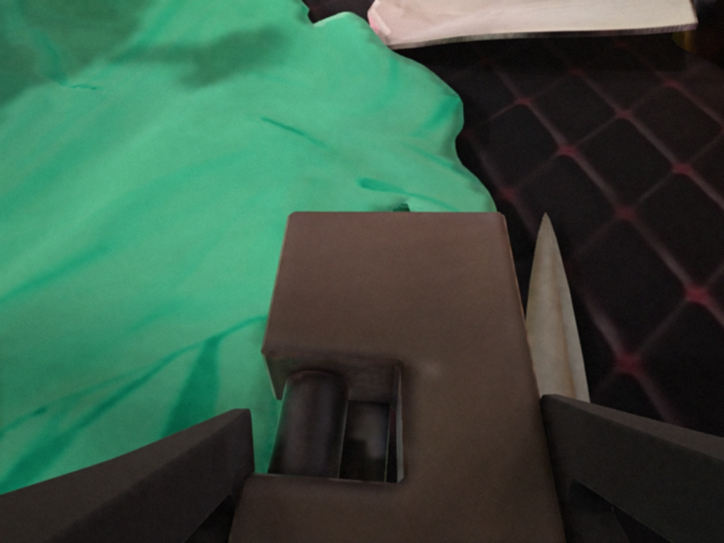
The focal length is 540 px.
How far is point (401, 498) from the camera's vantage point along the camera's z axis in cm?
7.6

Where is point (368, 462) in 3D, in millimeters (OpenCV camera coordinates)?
(1, 34, 95)

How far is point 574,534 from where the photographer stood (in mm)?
73

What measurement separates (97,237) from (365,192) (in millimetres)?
105

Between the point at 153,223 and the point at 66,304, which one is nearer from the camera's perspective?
the point at 66,304

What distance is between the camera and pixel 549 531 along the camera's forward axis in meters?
0.07

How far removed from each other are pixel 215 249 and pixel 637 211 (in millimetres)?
180

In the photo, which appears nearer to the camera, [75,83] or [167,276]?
[167,276]

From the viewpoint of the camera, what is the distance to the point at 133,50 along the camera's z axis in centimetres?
33.1

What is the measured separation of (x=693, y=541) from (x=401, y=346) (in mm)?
51

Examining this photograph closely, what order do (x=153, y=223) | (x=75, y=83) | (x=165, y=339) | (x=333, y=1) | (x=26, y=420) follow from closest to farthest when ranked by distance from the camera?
(x=26, y=420), (x=165, y=339), (x=153, y=223), (x=75, y=83), (x=333, y=1)

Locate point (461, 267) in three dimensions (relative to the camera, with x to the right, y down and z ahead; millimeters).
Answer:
(19, -1, 103)

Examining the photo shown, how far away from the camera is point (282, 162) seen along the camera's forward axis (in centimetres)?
23.1

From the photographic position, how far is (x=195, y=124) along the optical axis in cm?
25.7

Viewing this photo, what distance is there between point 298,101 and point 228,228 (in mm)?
102

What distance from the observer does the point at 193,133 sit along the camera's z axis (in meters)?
0.25

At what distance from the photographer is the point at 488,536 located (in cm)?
7.3

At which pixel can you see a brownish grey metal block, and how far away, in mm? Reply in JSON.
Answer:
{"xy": [462, 399], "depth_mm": 86}
